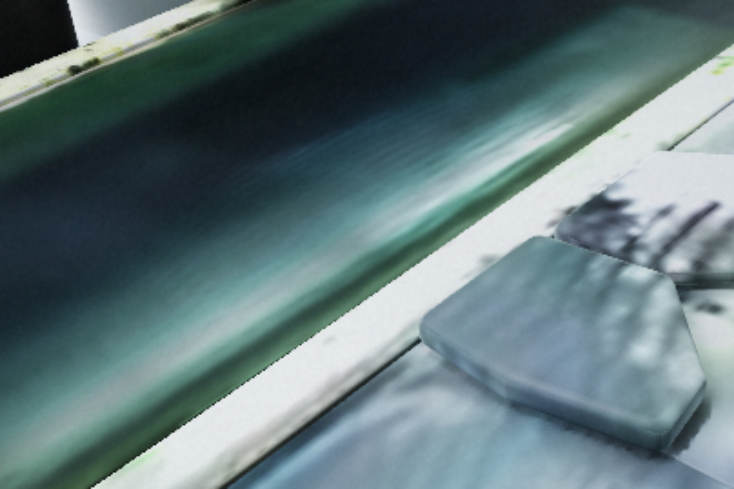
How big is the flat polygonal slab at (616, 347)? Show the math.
Real size ≈ 12.2 cm
Edge pixels: (458, 290), (706, 380)
Size in the image = √((706 − 458)² + (380 − 290)²) = 264 px
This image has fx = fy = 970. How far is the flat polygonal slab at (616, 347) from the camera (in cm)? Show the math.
Depth = focal length × real size / size in the image = 970 × 12.2 / 264 = 44.8 cm
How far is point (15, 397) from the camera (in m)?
0.49
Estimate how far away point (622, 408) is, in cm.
40.3
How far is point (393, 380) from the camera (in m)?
0.46
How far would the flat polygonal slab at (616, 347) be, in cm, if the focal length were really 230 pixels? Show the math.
Depth = focal length × real size / size in the image = 230 × 12.2 / 264 = 10.6 cm
